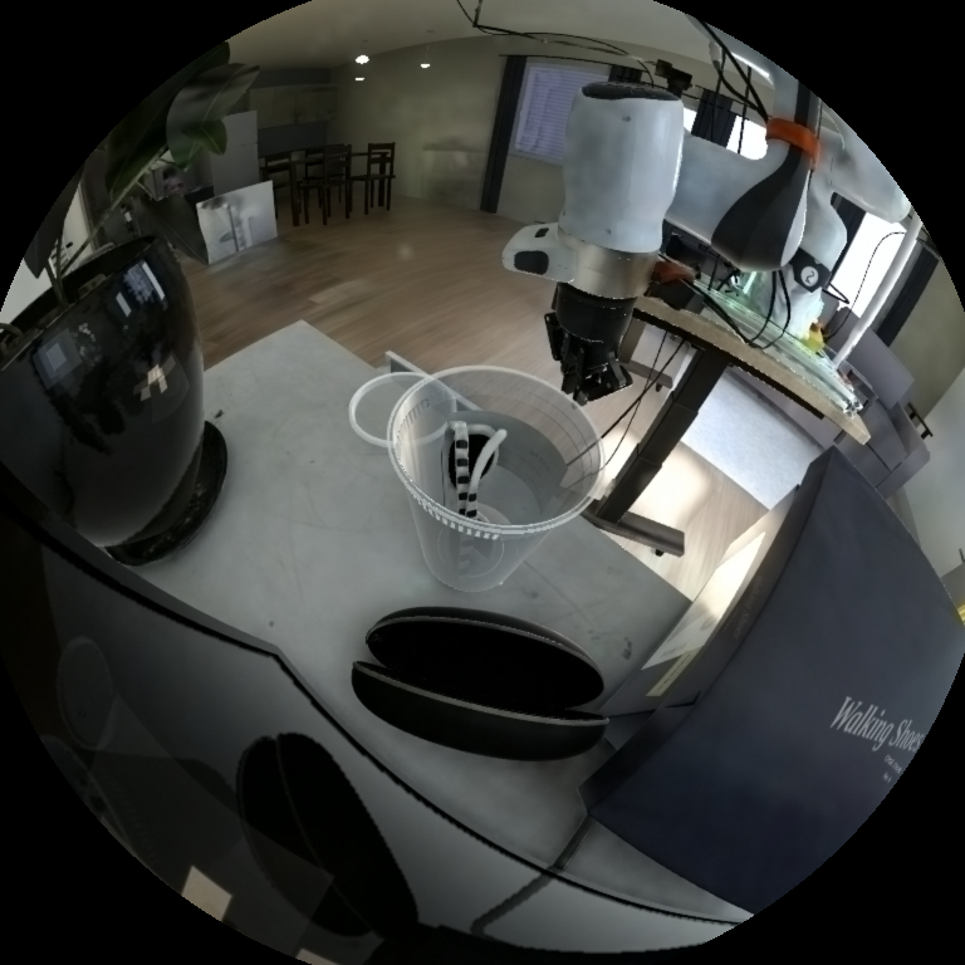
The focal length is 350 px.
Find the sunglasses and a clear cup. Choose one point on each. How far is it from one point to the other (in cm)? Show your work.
Sunglasses: at (465, 446), depth ≈ 23.0 cm
Clear cup: at (567, 446), depth ≈ 21.7 cm
Gap in the image plane ≈ 6.5 cm
Depth gap = 23.0 − 21.7 = 1.3 cm
Distance = √(gap in the image plane² + depth gap²) = √(6.5² + 1.3²) = 6.6 cm
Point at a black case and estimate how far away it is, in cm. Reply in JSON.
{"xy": [463, 667], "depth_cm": 23.0}
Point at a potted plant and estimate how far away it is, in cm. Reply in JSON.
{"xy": [123, 346], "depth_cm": 10.7}
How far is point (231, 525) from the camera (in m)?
0.263
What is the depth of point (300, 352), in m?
0.415
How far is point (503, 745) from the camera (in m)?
0.145
